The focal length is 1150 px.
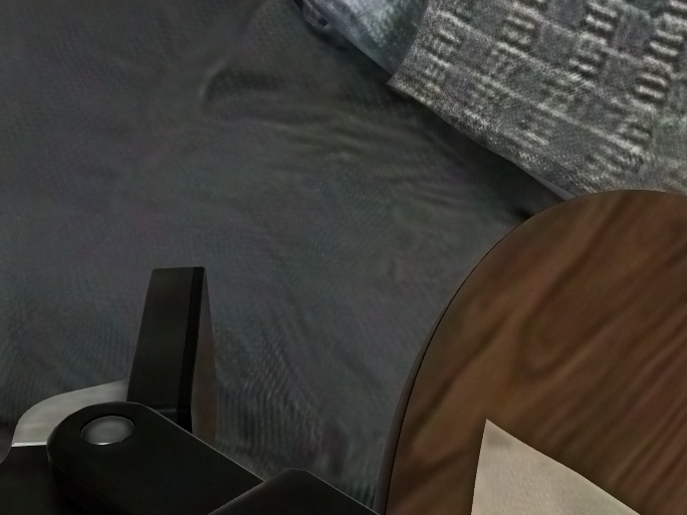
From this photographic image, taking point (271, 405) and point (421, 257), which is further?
point (421, 257)

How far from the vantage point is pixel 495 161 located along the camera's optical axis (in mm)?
1261

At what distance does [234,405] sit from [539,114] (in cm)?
38.9

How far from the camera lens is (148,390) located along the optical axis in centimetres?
12.2

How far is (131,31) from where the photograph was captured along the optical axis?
3.625 feet

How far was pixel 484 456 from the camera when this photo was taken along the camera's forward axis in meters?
0.395

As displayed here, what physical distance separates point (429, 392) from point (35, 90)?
71.8 centimetres

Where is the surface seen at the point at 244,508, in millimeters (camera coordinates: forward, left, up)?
(92, 8, -20)

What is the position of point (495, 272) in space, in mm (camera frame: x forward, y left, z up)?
(455, -60, -6)

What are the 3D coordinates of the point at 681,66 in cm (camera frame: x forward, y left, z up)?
(103.2, -30.1, 17.0)

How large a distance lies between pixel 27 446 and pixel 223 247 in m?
0.884

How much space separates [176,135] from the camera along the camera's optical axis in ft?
3.452

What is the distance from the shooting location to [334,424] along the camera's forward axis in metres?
0.970

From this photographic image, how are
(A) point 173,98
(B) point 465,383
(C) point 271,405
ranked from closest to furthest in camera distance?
(B) point 465,383 < (C) point 271,405 < (A) point 173,98

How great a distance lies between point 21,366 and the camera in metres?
0.825

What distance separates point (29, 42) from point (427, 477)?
2.599 feet

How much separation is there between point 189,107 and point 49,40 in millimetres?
140

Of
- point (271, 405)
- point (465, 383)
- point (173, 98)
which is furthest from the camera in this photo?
point (173, 98)

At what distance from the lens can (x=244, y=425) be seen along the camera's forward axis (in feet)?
2.982

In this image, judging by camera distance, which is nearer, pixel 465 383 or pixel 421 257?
pixel 465 383

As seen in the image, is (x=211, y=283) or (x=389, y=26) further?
(x=389, y=26)

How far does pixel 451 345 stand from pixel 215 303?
21.50 inches

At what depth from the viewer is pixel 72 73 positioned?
105.2 cm
